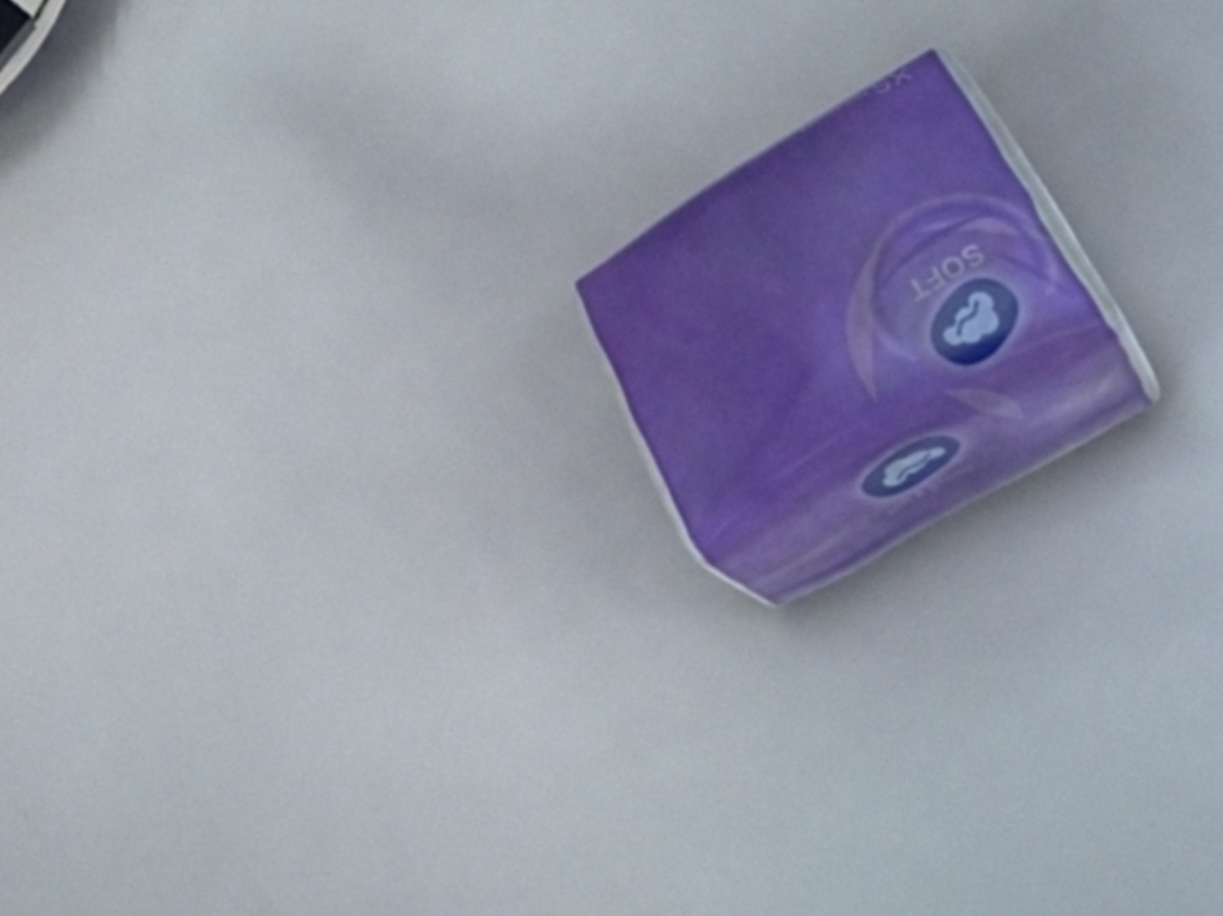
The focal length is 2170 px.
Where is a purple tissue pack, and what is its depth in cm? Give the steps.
Location: (776, 335)
Opposite edges: (639, 449), (1062, 215)
Apparent span = √((1062 - 639)² + (449 - 215)²) = 483 px
True span ≈ 12.5 cm
Distance = focal length × true span / apparent span = 2170 × 12.5 / 483 = 56.2 cm
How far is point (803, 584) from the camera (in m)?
0.61
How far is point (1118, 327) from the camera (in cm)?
53.8
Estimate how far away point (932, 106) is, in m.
0.57
